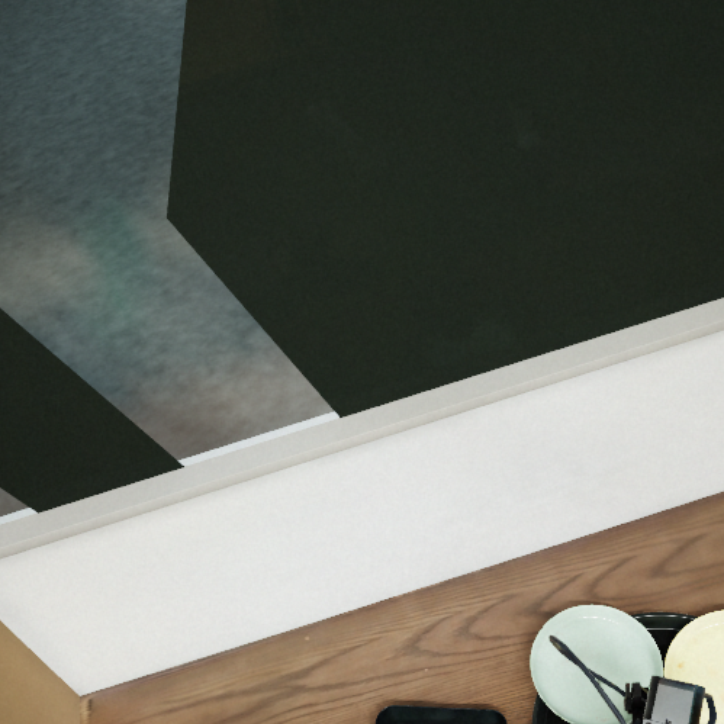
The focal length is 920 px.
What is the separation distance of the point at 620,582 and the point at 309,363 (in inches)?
23.77

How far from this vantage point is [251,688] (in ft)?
4.490

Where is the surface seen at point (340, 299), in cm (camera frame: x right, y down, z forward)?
(-2.4, -6.9, 109.8)

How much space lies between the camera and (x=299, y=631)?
1.424m

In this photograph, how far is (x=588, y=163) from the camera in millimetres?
1050

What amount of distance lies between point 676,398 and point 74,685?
1.009 m

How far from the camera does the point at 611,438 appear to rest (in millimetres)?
1299

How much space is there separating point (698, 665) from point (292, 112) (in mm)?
892

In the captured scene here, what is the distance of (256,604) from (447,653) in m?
0.300

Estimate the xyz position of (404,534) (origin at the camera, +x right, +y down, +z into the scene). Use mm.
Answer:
(63, 257, 1339)

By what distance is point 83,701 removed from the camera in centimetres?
142.1

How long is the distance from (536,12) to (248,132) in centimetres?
30.2

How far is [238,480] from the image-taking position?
119.5cm

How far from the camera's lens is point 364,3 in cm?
89.8

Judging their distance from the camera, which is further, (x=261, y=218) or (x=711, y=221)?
(x=711, y=221)

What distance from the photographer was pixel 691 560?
1356mm

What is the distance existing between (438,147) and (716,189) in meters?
0.356

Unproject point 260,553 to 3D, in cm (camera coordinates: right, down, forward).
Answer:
(-14.4, 27.5, 129.9)

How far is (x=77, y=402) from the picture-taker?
43.86 inches
